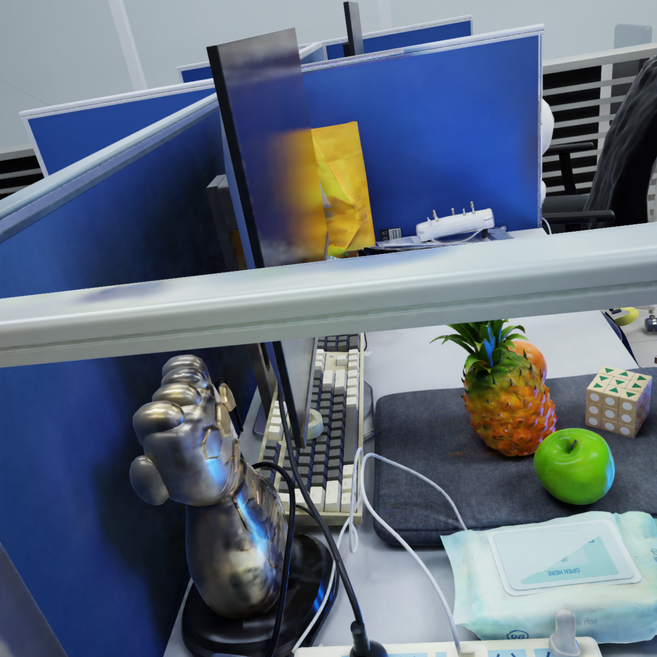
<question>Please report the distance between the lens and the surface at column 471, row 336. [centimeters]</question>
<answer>The surface at column 471, row 336 has a depth from the camera of 68.7 cm.</answer>
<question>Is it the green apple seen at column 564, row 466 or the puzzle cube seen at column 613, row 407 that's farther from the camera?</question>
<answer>In this photo, of the green apple seen at column 564, row 466 and the puzzle cube seen at column 613, row 407, the more distant one is the puzzle cube.</answer>
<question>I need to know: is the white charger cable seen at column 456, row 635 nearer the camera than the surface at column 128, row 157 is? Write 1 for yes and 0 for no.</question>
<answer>1</answer>
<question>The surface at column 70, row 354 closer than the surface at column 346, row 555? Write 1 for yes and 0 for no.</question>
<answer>1</answer>
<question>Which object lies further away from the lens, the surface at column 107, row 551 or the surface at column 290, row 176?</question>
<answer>Comparing the surface at column 107, row 551 with the surface at column 290, row 176, the object at greater depth is the surface at column 290, row 176.</answer>
